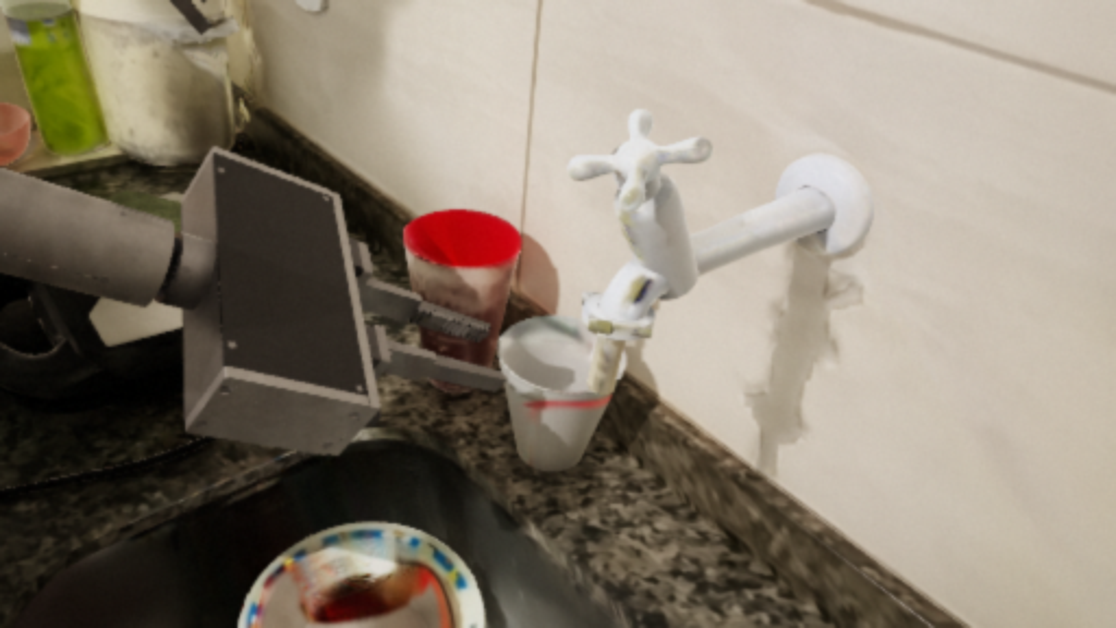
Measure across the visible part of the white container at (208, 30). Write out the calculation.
Physical size ≈ 7.7 cm
Edge pixels: (170, 40), (237, 23)
Apparent size = √((237 − 170)² + (40 − 23)²) = 69 px
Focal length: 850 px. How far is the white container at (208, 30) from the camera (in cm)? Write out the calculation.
Distance = focal length × physical size / apparent size = 850 × 7.7 / 69 = 94.9 cm
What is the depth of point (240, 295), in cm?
40.1
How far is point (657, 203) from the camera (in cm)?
35.2
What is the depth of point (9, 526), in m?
0.54
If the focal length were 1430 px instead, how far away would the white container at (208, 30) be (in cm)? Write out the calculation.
Distance = focal length × physical size / apparent size = 1430 × 7.7 / 69 = 159.6 cm
